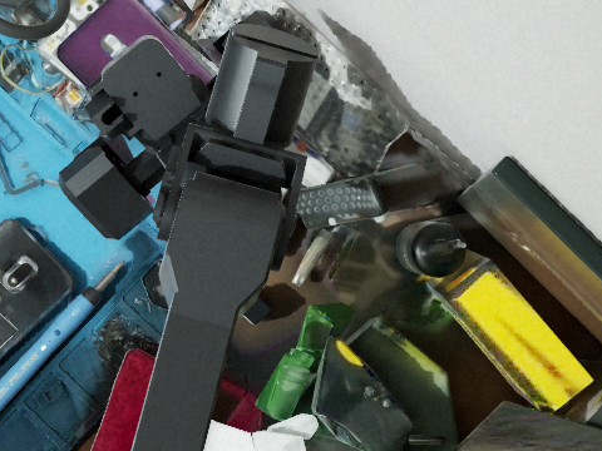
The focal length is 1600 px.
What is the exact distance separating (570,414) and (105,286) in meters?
0.348

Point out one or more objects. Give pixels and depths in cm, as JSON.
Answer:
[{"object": "black phone", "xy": [14, 293], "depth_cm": 117.2}, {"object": "small gray keypad", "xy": [340, 201], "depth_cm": 115.6}, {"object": "black bottle", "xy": [434, 254], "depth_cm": 107.6}]

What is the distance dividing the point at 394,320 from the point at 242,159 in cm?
27.3

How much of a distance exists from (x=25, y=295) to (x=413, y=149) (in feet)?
1.002

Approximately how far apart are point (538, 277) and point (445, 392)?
4.44 inches

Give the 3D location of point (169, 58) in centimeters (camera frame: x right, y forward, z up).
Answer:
(-8.5, 104.1, 10.9)

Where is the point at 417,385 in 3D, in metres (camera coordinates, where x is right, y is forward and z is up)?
(0.083, 1.142, -0.114)

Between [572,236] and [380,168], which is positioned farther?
[380,168]

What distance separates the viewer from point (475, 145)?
39.58 inches

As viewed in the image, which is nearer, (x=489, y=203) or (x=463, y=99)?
(x=463, y=99)

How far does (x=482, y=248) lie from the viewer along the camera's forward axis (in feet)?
3.914

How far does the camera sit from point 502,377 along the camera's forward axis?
1.198 m

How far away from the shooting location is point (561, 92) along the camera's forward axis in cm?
71.5

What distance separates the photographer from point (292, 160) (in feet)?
3.202

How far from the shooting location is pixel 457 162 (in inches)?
44.14

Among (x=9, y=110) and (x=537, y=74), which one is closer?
(x=537, y=74)

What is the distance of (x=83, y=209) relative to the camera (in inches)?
43.00

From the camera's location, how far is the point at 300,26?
1.114m
